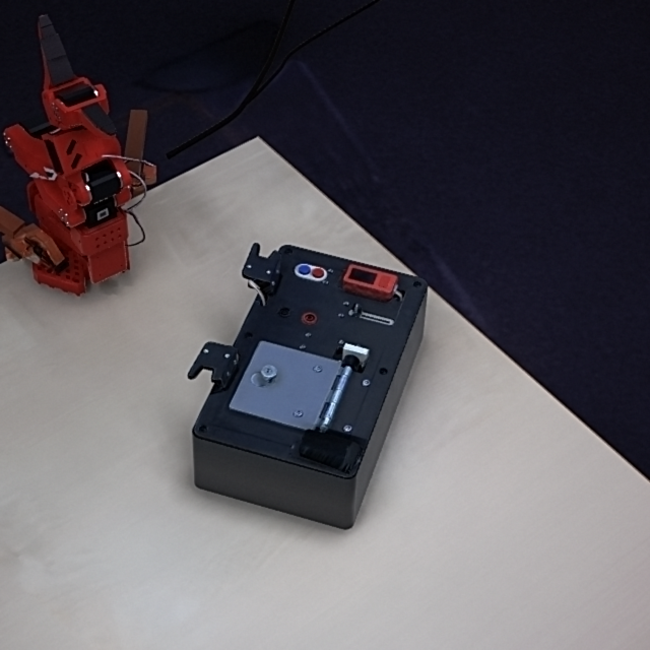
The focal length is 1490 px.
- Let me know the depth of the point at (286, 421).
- 4.4 feet
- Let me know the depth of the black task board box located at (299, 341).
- 4.6 feet
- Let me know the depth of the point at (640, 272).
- 8.6 feet
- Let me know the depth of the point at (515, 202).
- 8.9 feet
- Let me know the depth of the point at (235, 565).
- 4.4 feet
